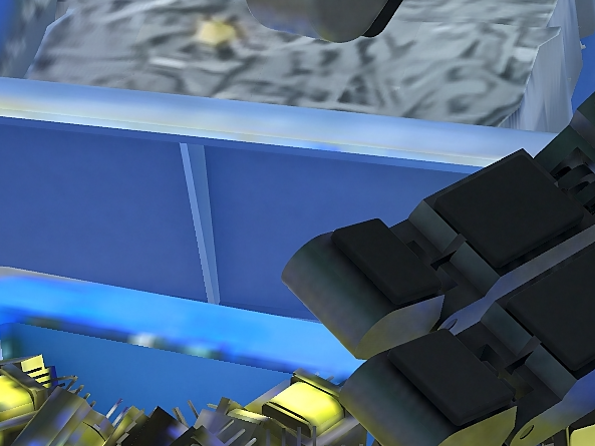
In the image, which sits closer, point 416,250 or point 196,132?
point 416,250

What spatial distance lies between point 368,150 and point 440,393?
19.6 centimetres

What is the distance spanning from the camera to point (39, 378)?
601 millimetres

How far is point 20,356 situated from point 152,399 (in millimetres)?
36

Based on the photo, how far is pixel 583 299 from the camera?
501 millimetres

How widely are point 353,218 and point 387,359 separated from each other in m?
0.22

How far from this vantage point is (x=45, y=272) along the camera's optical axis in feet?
2.40

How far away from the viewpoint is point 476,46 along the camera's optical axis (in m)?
0.77

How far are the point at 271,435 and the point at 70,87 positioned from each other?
0.17 meters

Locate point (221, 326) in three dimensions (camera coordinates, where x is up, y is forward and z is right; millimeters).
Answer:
(-26, 601, -19)

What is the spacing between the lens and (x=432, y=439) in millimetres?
460

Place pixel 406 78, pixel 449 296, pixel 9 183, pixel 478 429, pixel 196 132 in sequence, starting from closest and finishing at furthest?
pixel 478 429
pixel 449 296
pixel 196 132
pixel 9 183
pixel 406 78

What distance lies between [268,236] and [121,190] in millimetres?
45

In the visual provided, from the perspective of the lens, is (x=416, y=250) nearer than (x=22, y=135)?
Yes

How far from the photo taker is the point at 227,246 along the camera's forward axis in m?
0.71

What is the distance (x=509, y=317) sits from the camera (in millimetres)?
497

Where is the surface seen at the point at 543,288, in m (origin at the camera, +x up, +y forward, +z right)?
(-0.014, 0.501, 0.051)

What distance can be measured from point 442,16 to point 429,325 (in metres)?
0.30

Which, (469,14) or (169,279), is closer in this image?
(169,279)

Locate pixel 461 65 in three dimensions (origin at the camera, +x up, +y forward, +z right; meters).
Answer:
(0.050, 0.760, 0.051)

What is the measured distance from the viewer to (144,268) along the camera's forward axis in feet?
2.37

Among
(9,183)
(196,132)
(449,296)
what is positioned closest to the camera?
(449,296)

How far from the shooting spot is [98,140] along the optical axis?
0.69 m
